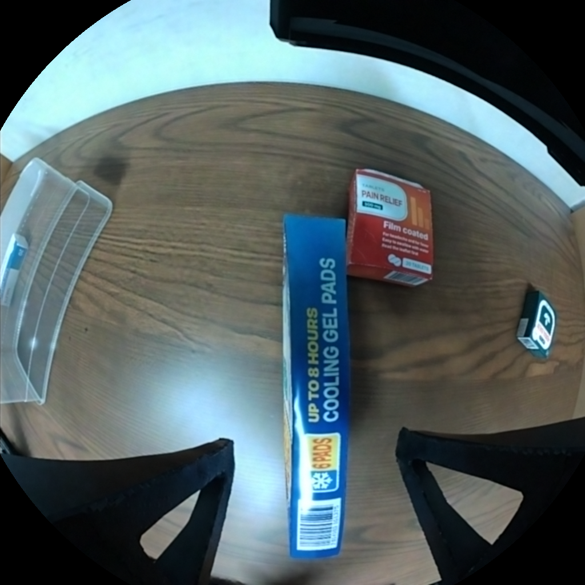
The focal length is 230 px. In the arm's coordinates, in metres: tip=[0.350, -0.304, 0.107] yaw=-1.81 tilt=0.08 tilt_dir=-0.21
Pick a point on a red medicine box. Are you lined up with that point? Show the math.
Red medicine box: at (401, 245)
Spot straight below the gripper: (305, 385)
Error right in the image: about 0.070 m
Error up in the image: about 0.106 m
Image right, in the arm's axes = (cos(yaw), sin(yaw)) = (cos(-1.81), sin(-1.81)) = (-0.237, -0.972)
Image up, in the arm's axes = (-sin(yaw), cos(yaw)) = (0.972, -0.237)
Move = error right * image right + error up * image up = 0.070 * (-0.237, -0.972) + 0.106 * (0.972, -0.237) = (0.086, -0.093) m
New position = tip + move = (0.350, -0.304) + (0.086, -0.093) = (0.436, -0.397) m
Length of the move = sqrt(0.086^2 + (-0.093)^2) = 0.127 m
Lined up (within 0.02 m)? 0.127 >= 0.02, so no
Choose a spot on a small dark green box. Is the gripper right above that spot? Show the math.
Small dark green box: at (540, 313)
Spot straight below the gripper: (305, 385)
Error right in the image: about 0.278 m
Error up in the image: about 0.048 m
Image right, in the arm's axes = (cos(yaw), sin(yaw)) = (cos(-1.81), sin(-1.81)) = (-0.237, -0.972)
Image up, in the arm's axes = (-sin(yaw), cos(yaw)) = (0.972, -0.237)
Move = error right * image right + error up * image up = 0.278 * (-0.237, -0.972) + 0.048 * (0.972, -0.237) = (-0.019, -0.282) m
New position = tip + move = (0.350, -0.304) + (-0.019, -0.282) = (0.331, -0.586) m
Length of the move = sqrt((-0.019)^2 + (-0.282)^2) = 0.283 m
Lined up (within 0.02 m)? 0.283 >= 0.02, so no
